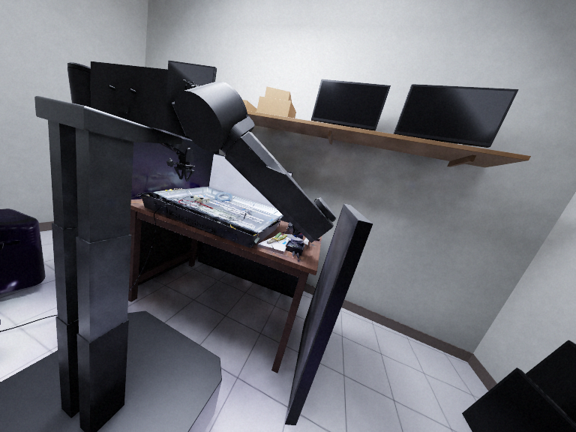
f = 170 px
Query: I'm trying to figure out if point (279, 205) or point (466, 25) is closer to the camera. Which?
Result: Point (279, 205).
Query: how far away is point (555, 355) from the camera in this shot
In inches, please.
Result: 35 inches.
Query: How far are point (508, 219) and the opened television near (181, 195) from each other in inches?
Result: 91 inches.
Query: Compute the depth of the opened television near (181, 195) in camera coordinates. In inches, please.
Result: 45 inches.
